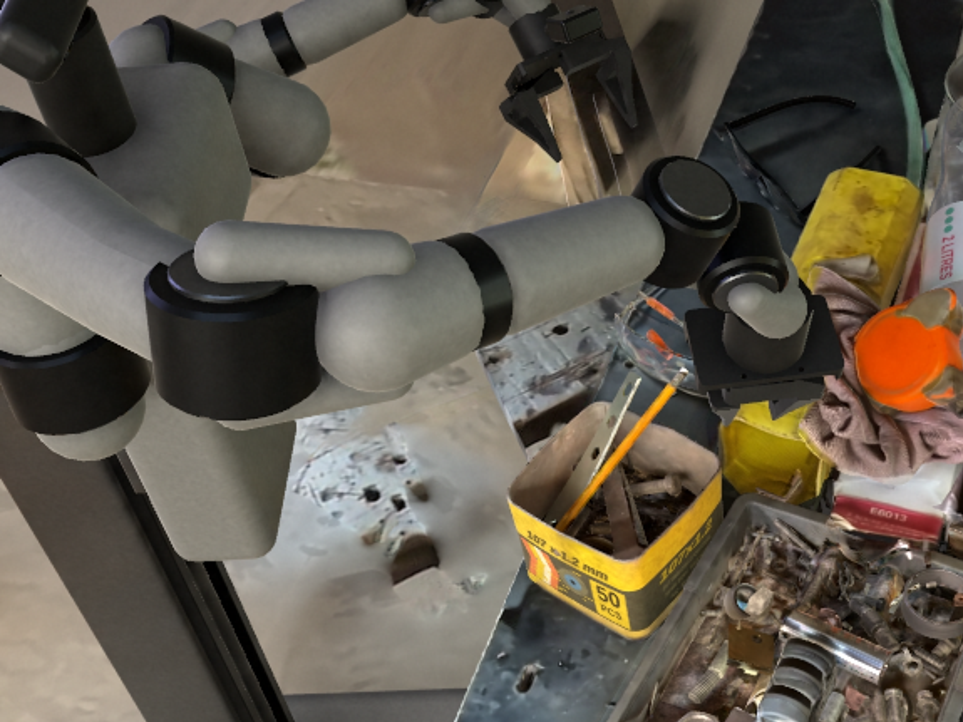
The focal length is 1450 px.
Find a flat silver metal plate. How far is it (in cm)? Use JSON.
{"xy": [585, 468], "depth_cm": 120.2}
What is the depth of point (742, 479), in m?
1.242
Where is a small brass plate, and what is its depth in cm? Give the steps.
Location: (742, 642)
Edge pixels: (728, 644), (773, 655)
Size in pixels = √((773 - 728)² + (655 - 644)²) = 46 px
Actual size ≈ 3.8 cm
Distance from the camera = focal length × actual size / size in pixels = 1450 × 3.8 / 46 = 119.8 cm
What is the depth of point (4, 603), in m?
2.437
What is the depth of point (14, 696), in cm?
230.9
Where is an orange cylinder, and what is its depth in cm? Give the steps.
Location: (923, 366)
Edge pixels: (902, 303), (924, 408)
Size in pixels = √((924 - 902)² + (408 - 303)²) = 107 px
Actual size ≈ 8.8 cm
Distance from the camera = focal length × actual size / size in pixels = 1450 × 8.8 / 107 = 119.3 cm
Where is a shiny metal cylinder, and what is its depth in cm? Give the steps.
Location: (803, 627)
Edge pixels: (782, 621), (887, 669)
Size in pixels = √((887 - 782)² + (669 - 621)²) = 115 px
Actual size ≈ 8.6 cm
Distance from the camera = focal length × actual size / size in pixels = 1450 × 8.6 / 115 = 108.4 cm
